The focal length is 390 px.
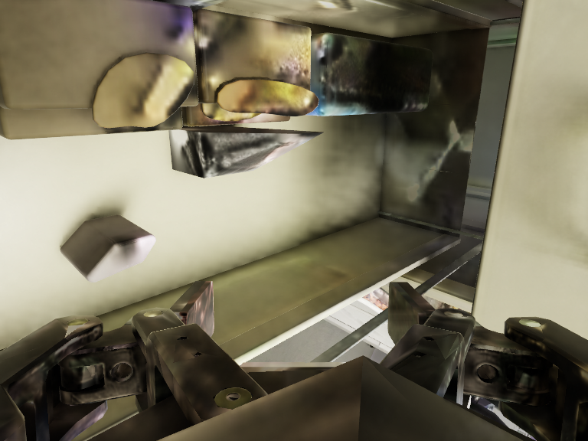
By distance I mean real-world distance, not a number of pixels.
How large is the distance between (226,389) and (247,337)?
316mm

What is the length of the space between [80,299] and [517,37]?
438 mm

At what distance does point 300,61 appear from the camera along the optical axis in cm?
36.9

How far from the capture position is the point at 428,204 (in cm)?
65.7

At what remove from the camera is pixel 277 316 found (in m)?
0.402

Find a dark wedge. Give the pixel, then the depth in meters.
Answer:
[237,145], 0.367 meters

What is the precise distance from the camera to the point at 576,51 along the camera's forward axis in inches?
9.47

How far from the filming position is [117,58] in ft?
0.849

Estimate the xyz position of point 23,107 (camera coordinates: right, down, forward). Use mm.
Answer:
(-161, -67, 231)

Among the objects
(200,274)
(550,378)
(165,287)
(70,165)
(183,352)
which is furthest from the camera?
(200,274)

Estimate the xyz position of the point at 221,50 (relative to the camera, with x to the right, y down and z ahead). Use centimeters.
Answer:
(-5.8, -13.7, 31.0)

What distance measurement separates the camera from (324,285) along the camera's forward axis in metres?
0.470

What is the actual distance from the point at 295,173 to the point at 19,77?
37.1 centimetres

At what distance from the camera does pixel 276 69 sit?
0.352m

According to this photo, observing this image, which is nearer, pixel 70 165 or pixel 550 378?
pixel 550 378

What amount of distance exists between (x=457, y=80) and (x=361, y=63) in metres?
0.222

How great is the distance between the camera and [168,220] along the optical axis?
1.428ft

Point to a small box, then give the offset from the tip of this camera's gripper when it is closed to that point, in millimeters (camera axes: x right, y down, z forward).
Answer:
(108,240), offset (-161, -16, 164)

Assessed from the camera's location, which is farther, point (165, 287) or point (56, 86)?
point (165, 287)
